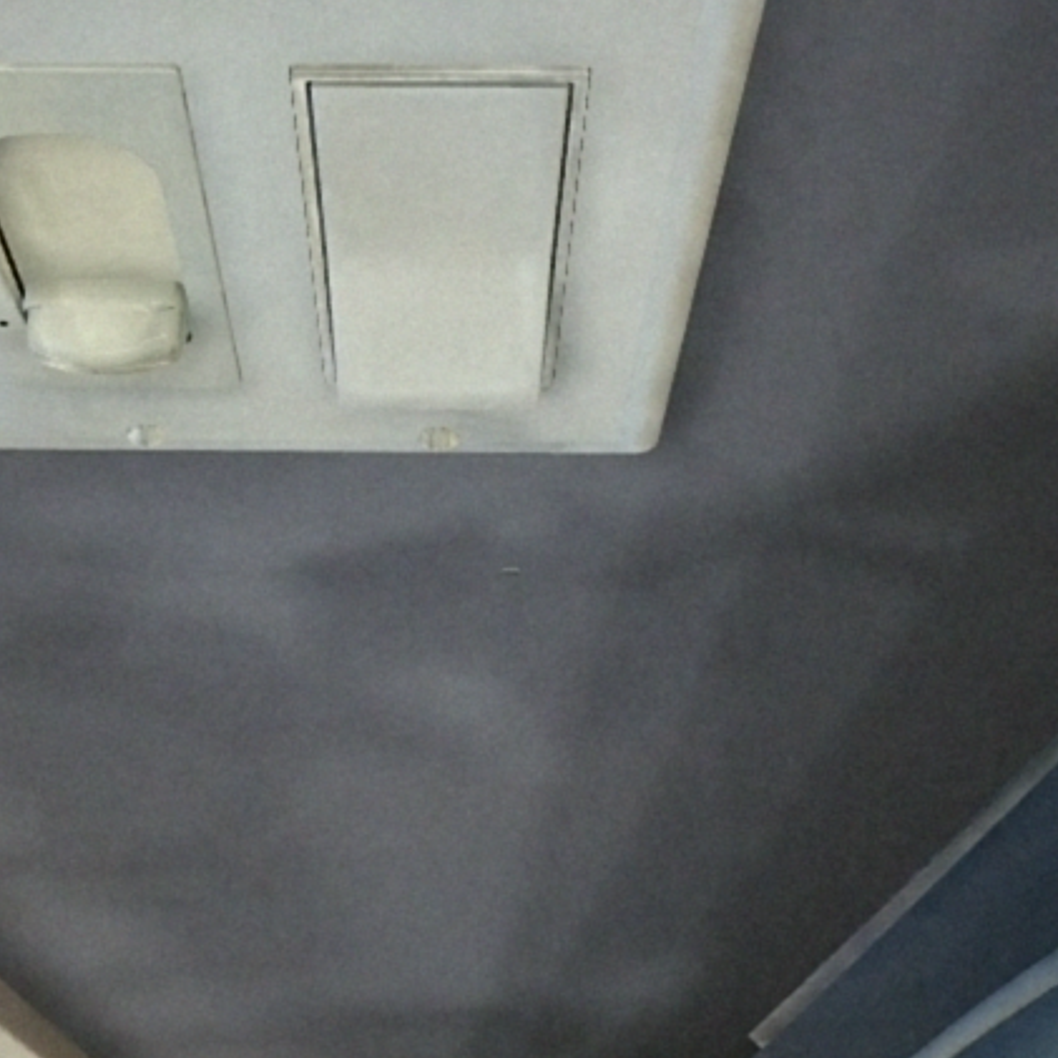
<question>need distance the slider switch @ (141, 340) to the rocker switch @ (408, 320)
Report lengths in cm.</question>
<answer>~3.6 centimeters</answer>
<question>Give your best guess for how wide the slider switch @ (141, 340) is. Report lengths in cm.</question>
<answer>~1.3 centimeters</answer>
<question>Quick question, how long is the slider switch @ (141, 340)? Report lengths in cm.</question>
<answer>~2.2 centimeters</answer>
